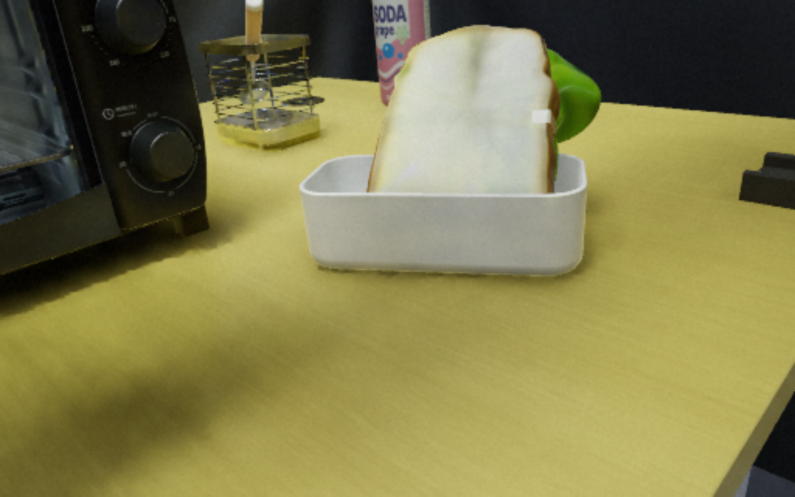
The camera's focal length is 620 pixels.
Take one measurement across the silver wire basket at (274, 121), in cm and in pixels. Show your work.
True span ≈ 9.9 cm
Opposite edges: (254, 45), (268, 151)
Span in the image = sqrt((268 - 254)^2 + (151 - 45)^2) = 107 px
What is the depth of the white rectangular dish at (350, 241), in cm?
32.9
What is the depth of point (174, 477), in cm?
21.8
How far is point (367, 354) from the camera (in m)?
0.278
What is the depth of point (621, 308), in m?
0.297
